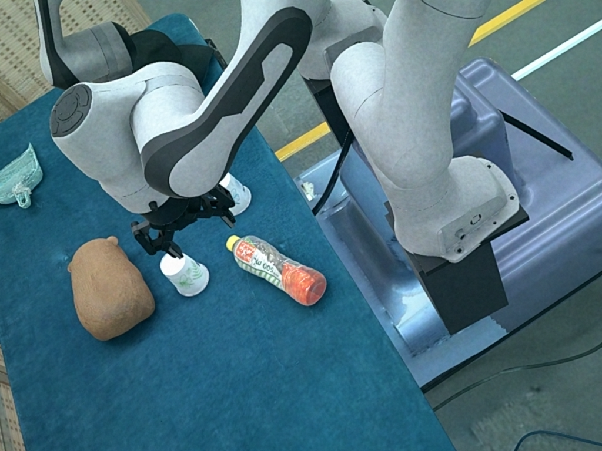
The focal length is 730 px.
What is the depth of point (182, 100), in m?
0.830
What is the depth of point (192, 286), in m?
1.418
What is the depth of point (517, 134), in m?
1.767
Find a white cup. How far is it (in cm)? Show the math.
Position in the image: (186, 283)
Endpoints: (172, 283), (195, 261)
Span in pixels = sqrt((195 - 172)^2 + (283 - 261)^2) = 32 px
Physical span: about 6.0 cm
Depth = focal length * physical span / span in pixels = 730 * 6.0 / 32 = 136.9 cm
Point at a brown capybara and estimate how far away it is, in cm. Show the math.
Position in the image: (103, 266)
Endpoints: (82, 246), (128, 329)
Span in pixels = sqrt((128 - 82)^2 + (329 - 246)^2) = 95 px
Physical span: about 19.6 cm
Depth = focal length * physical span / span in pixels = 730 * 19.6 / 95 = 150.6 cm
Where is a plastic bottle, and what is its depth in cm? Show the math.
Position in the image: (293, 283)
Endpoints: (233, 244), (322, 294)
Span in pixels = sqrt((322 - 233)^2 + (294 - 244)^2) = 102 px
Physical span: about 19.6 cm
Depth = focal length * physical span / span in pixels = 730 * 19.6 / 102 = 140.3 cm
